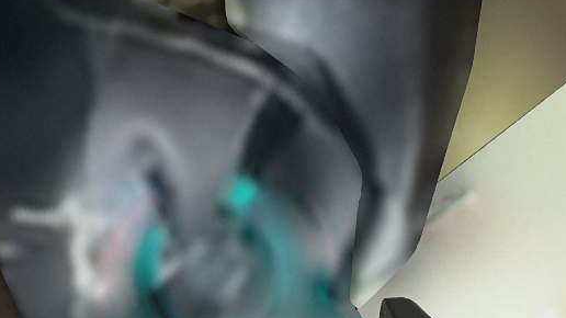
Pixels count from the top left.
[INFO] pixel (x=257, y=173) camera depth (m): 0.17
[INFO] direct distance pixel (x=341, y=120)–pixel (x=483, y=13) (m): 0.04
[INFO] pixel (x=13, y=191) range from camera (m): 0.17
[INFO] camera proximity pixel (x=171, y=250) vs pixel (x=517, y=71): pixel (x=171, y=250)
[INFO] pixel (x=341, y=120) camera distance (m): 0.17
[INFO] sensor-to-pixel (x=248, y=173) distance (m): 0.17
